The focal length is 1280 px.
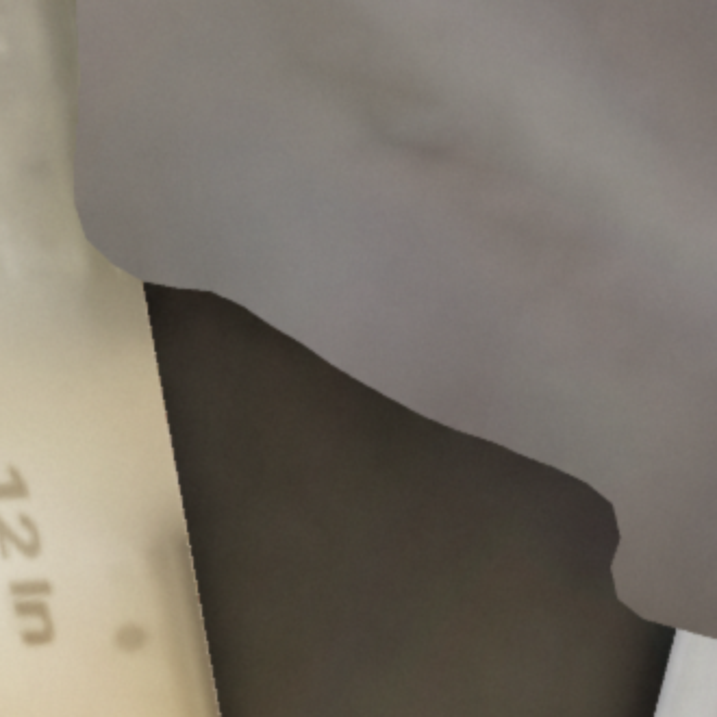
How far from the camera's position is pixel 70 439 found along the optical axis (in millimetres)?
187

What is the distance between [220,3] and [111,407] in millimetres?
71

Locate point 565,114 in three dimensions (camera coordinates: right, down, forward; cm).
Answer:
(2.2, -2.6, 13.5)

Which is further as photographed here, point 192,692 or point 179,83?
point 192,692

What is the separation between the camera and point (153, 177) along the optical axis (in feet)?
0.455

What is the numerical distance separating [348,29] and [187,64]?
0.018 meters

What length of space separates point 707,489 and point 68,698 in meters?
0.107

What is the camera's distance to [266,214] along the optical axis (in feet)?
0.453

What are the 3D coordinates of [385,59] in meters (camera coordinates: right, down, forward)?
(0.003, -0.032, 0.136)

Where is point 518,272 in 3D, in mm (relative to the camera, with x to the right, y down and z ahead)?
(17, -9, 137)

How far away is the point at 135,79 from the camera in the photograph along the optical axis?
0.139m

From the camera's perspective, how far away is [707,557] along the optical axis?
14.6 cm

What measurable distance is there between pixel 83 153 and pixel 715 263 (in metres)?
0.069

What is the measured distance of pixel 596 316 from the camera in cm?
13.8

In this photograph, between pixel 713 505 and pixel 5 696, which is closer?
pixel 713 505

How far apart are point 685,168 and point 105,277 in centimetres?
8.4

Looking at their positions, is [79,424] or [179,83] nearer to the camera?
[179,83]

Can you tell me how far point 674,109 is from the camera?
0.135 metres

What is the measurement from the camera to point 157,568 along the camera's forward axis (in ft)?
0.649

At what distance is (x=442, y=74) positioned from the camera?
0.135 m
